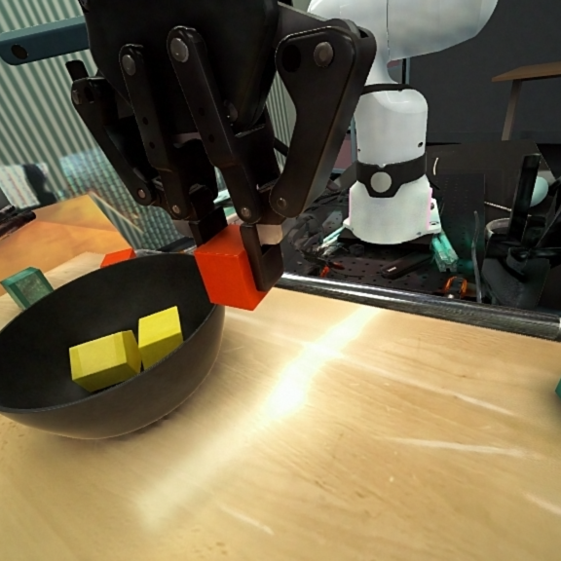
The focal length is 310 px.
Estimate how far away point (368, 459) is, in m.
0.177
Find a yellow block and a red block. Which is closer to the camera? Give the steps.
Yellow block: pixel (90, 361), depth: about 23.8 cm
Red block: pixel (219, 275), depth: about 15.4 cm
Comparison: 15.4 < 23.8
Answer: red block
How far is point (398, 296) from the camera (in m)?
0.323
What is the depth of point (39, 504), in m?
0.188
